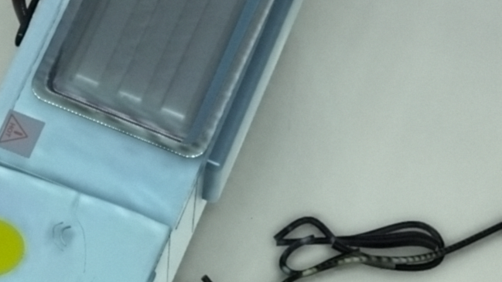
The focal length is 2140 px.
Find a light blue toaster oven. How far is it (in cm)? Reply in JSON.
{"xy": [70, 246], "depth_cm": 169.9}
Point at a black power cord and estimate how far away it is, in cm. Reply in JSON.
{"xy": [384, 238], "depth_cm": 190.7}
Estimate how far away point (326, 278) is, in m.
1.909
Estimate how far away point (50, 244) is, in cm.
170.0
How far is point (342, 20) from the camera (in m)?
1.974
